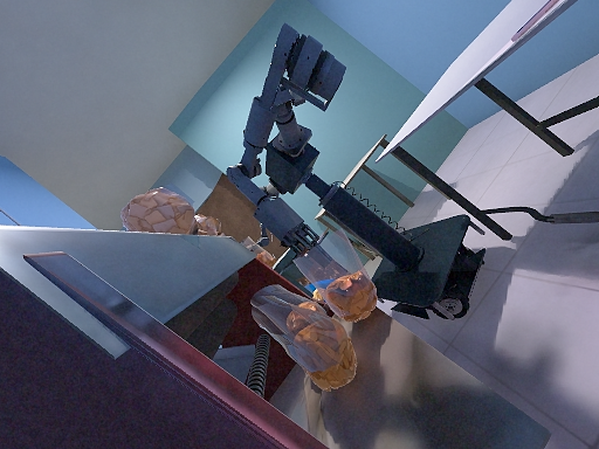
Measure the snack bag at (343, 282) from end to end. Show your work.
Physical size ≈ 19.1 cm
Endpoints: (318, 245), (366, 317)
Size in pixels = √((366 − 318)² + (317 − 245)²) = 87 px
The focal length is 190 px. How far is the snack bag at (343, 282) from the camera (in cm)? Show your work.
Depth = focal length × physical size / size in pixels = 190 × 19.1 / 87 = 41.7 cm
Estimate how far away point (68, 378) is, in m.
0.104
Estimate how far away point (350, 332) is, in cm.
47.6
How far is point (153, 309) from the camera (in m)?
0.141
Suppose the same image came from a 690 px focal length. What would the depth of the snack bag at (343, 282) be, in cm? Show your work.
Depth = focal length × physical size / size in pixels = 690 × 19.1 / 87 = 151.5 cm
